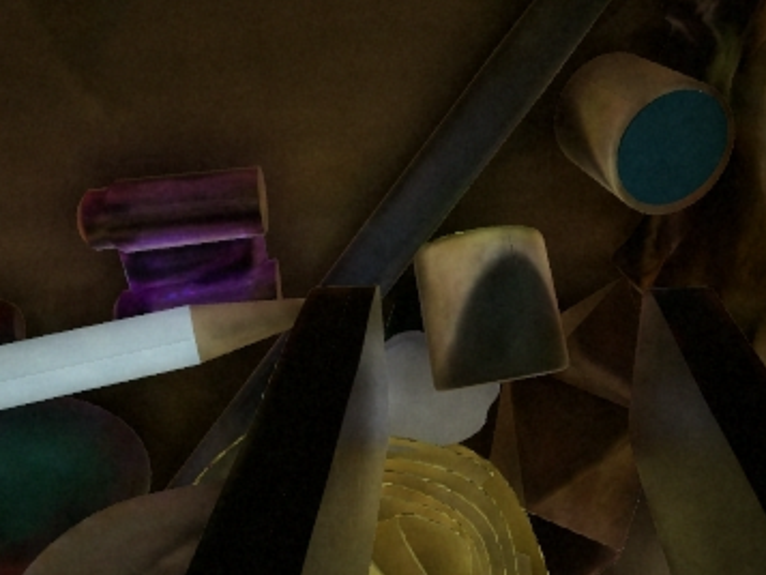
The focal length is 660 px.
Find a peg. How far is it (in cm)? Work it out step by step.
Pixel: (507, 327)
Endpoints: (474, 230), (503, 381)
Size in pixels = sqrt((503 - 474)^2 + (381 - 230)^2) = 154 px
True size ≈ 1.9 cm
Distance from the camera = focal length * true size / size in pixels = 660 * 1.9 / 154 = 8.1 cm
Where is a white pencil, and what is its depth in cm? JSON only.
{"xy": [230, 329], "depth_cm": 7.9}
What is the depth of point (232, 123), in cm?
8.4
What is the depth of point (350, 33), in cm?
8.4
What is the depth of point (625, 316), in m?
0.11
